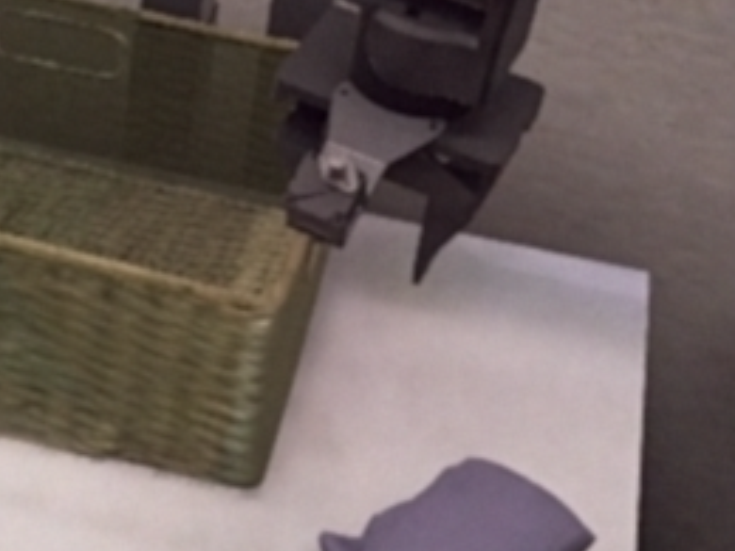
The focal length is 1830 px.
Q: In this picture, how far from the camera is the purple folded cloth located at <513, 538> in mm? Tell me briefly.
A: About 830 mm from the camera.
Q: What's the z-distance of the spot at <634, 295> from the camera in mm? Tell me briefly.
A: It's about 1115 mm away.
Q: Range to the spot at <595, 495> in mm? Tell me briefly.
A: Approximately 952 mm.
